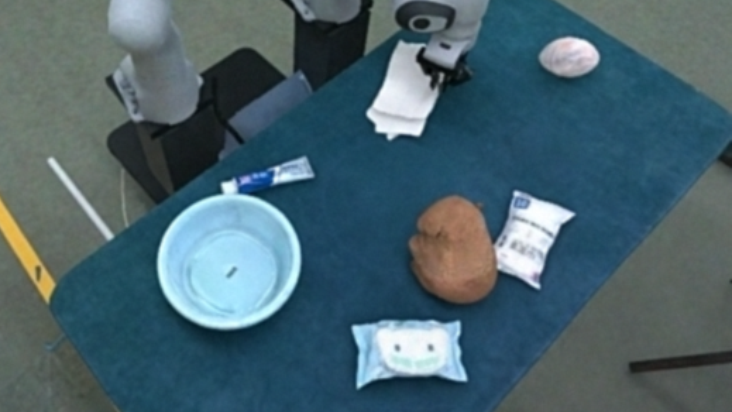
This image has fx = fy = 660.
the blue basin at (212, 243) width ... 0.26 metres
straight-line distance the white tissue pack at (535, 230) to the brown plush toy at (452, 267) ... 0.24 metres
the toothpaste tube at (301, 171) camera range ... 1.39 metres
